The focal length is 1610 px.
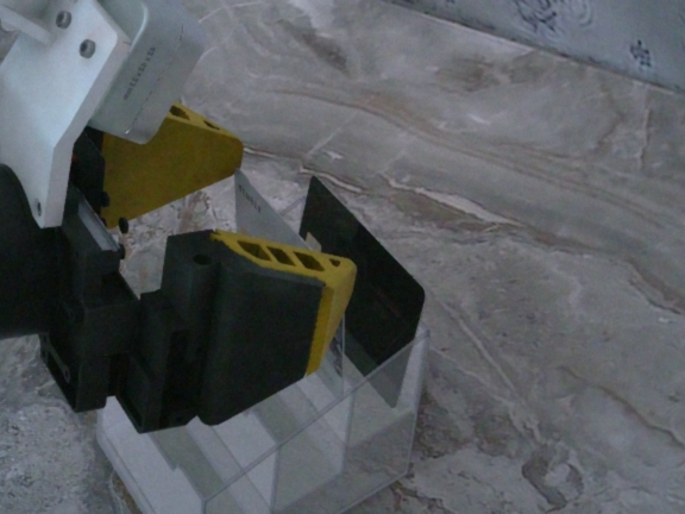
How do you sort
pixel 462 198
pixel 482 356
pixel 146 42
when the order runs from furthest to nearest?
1. pixel 462 198
2. pixel 482 356
3. pixel 146 42

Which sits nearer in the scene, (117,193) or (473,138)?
(117,193)

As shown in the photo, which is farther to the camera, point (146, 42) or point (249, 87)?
point (249, 87)

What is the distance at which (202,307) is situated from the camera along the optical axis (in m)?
0.491

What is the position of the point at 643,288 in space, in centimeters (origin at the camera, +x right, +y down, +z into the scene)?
(12.4, 1.3, 65.8)

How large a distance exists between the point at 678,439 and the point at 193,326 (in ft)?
0.682

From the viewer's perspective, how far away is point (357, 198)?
2.407ft

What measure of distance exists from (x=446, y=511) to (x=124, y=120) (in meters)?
0.207

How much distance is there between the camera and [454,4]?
81.2 cm

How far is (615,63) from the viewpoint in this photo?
2.498 feet

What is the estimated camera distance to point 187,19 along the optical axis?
0.482 metres

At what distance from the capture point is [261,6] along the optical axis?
0.858 metres

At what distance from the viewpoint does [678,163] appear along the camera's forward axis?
0.707 metres

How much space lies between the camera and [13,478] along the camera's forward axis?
654 millimetres

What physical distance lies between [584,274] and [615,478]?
107 mm

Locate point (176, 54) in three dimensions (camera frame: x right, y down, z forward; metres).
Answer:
(-0.049, -0.060, 0.478)

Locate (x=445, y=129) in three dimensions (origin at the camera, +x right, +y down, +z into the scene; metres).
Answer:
(0.048, -0.060, 0.756)

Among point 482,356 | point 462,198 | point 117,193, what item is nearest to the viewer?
point 117,193

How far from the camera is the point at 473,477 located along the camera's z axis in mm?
607

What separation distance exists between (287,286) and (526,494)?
15.4cm

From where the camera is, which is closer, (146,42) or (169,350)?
(146,42)

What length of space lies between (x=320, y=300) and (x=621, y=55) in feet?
0.984

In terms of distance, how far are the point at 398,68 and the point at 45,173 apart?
0.338 metres
